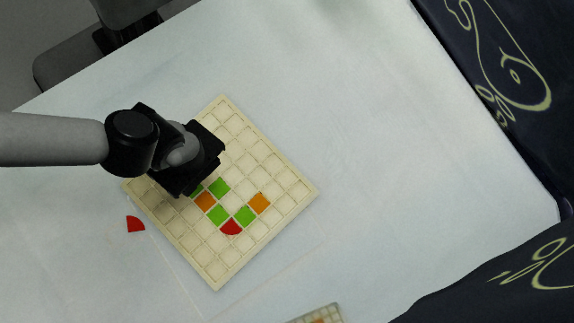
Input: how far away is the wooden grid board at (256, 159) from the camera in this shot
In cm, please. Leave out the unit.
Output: 115.7
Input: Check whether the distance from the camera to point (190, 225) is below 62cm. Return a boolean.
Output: False
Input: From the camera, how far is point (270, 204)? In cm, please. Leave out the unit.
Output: 114.1
